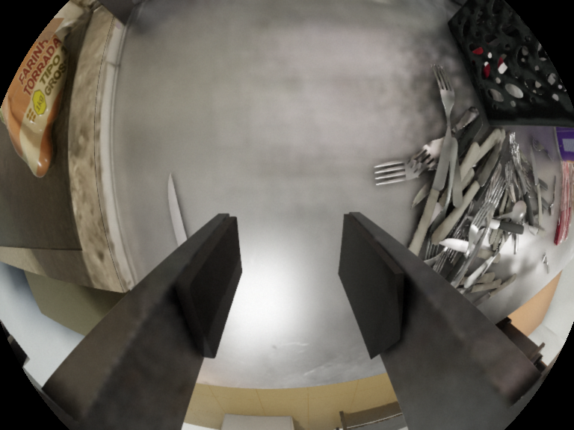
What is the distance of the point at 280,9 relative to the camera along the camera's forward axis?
6.64 inches

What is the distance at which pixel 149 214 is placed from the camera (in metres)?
0.216

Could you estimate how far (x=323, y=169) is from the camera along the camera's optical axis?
20.9 cm

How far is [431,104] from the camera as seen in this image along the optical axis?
192mm

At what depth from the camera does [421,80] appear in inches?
7.33

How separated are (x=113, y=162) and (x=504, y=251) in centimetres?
63.4

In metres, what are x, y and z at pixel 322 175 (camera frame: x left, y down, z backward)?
(-0.036, -0.040, -0.210)

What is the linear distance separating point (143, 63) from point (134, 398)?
0.322 meters

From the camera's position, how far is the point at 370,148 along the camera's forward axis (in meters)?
0.204

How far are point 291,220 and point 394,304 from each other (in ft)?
0.610

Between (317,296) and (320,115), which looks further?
(317,296)

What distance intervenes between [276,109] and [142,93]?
17.4 cm

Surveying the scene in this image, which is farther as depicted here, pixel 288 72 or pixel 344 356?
pixel 344 356

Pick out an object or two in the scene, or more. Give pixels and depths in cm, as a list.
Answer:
- dark handled knife (511,228): 19.9 cm
- black perforated basket (488,101): 16.9 cm
- beige handled knife (420,235): 21.1 cm
- spoon (517,210): 19.2 cm

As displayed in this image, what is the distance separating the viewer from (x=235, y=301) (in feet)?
0.780

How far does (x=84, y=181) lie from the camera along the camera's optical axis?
0.590ft

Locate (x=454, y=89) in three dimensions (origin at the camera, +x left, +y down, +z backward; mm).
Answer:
(-228, -171, -186)
